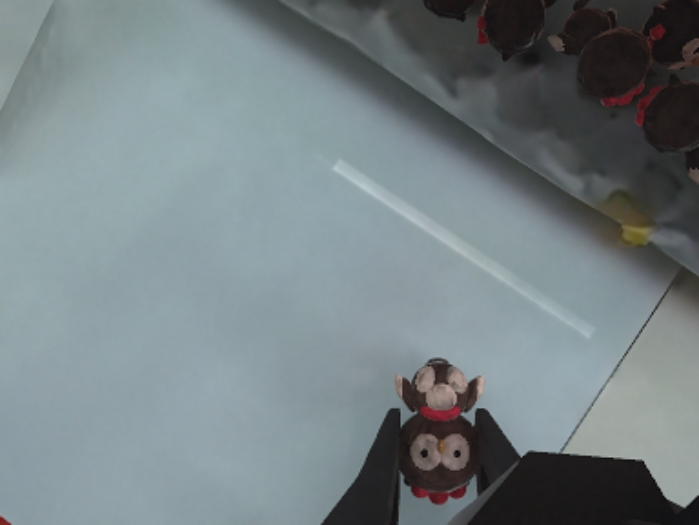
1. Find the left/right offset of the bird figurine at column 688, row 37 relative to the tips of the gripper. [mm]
right 83
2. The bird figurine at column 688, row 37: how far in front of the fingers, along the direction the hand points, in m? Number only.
0.071
